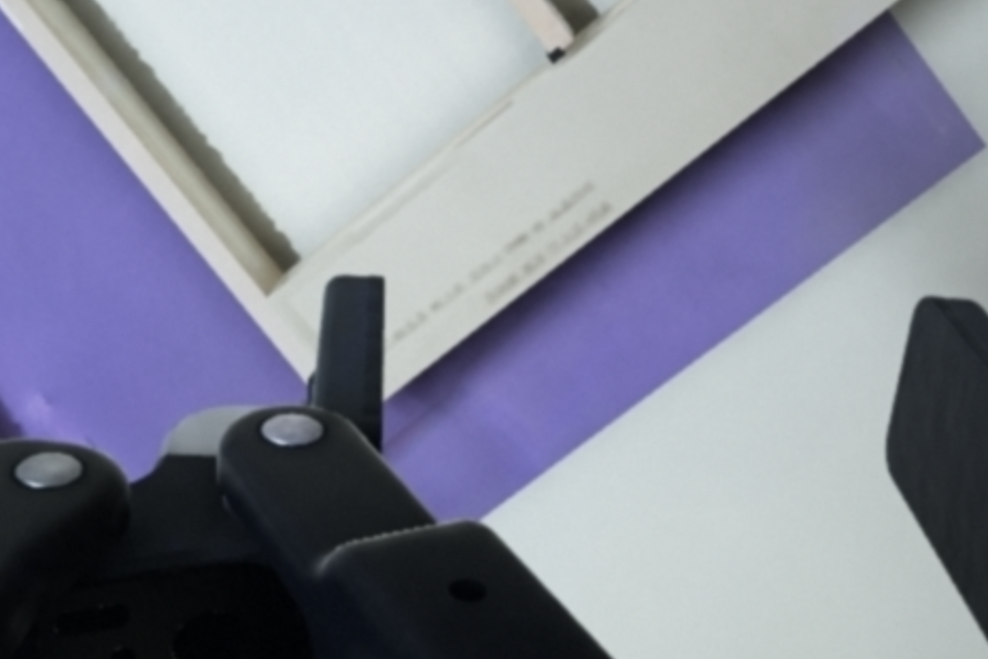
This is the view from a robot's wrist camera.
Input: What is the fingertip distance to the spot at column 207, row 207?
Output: Roughly 190mm
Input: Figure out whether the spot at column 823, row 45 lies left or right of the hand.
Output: Right
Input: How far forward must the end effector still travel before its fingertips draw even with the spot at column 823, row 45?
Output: Roughly 156mm
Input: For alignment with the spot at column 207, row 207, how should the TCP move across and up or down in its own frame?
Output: Left by 71mm; down by 44mm
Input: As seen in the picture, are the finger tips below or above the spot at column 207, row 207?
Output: Below
